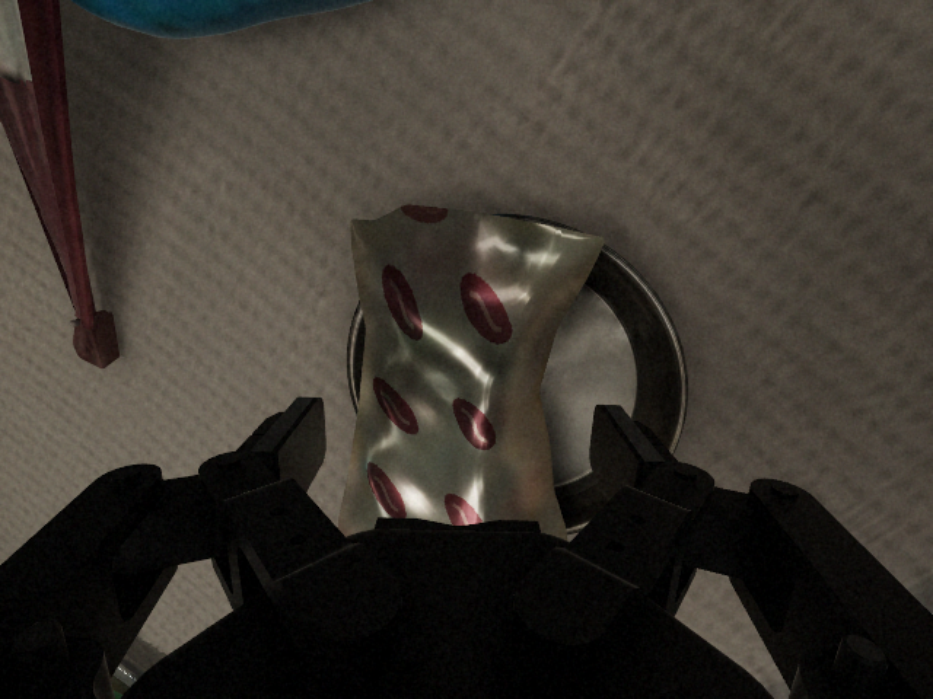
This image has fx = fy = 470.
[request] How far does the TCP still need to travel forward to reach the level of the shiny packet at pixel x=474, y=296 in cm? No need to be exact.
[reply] 1 centimetre
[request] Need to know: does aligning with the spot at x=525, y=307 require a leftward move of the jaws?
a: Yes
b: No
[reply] b
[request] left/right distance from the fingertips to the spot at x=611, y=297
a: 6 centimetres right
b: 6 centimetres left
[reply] a
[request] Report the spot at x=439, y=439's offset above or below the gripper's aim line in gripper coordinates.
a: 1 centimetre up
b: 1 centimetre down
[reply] b
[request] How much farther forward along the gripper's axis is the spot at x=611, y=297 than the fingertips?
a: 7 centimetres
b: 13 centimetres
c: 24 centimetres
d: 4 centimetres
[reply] d
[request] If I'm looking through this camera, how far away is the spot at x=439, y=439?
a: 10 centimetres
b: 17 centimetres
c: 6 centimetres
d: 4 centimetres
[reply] b
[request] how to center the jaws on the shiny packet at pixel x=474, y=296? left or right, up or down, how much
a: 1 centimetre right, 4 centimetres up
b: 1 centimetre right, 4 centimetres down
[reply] a
